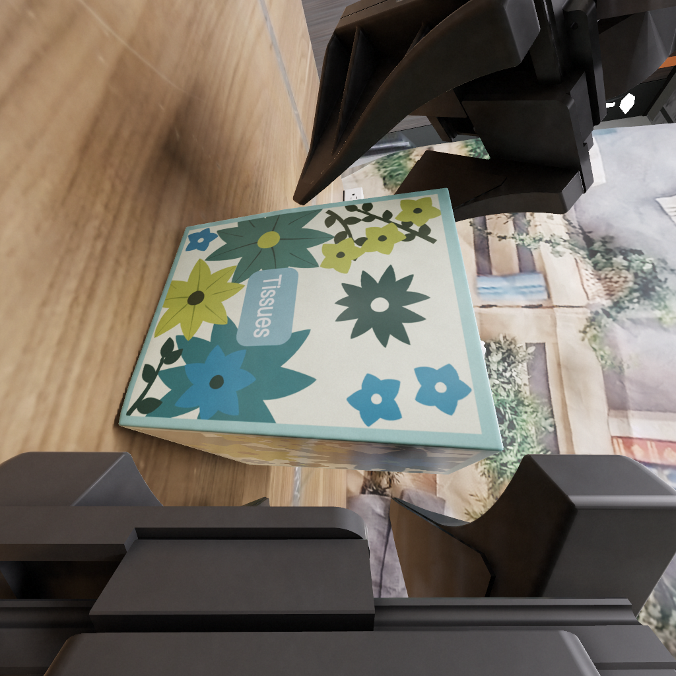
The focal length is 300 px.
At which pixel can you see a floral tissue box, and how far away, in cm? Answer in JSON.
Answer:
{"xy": [368, 282], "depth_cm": 11.6}

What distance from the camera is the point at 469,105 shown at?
142 millimetres

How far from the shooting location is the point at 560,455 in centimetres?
5.1

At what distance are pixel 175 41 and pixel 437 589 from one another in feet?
0.880

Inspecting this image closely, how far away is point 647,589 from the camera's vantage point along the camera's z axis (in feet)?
0.163

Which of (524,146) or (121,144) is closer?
(121,144)

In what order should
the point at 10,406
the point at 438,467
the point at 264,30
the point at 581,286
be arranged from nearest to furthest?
the point at 10,406, the point at 438,467, the point at 264,30, the point at 581,286

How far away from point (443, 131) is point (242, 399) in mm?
201

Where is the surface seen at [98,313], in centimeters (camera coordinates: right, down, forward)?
(-8.7, -0.9, 10.8)

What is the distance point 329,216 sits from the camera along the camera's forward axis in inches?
5.43

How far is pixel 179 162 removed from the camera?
15.6cm

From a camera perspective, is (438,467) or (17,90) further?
(438,467)

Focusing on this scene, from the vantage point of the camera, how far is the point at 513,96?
4.85 inches

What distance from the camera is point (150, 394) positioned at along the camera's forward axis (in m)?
0.112

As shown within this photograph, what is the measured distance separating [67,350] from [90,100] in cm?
9.3

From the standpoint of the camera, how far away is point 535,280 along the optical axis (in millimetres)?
575

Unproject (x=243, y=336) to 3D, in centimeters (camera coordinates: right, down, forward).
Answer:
(-3.6, -0.1, 11.5)

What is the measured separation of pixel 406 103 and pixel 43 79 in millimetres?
124
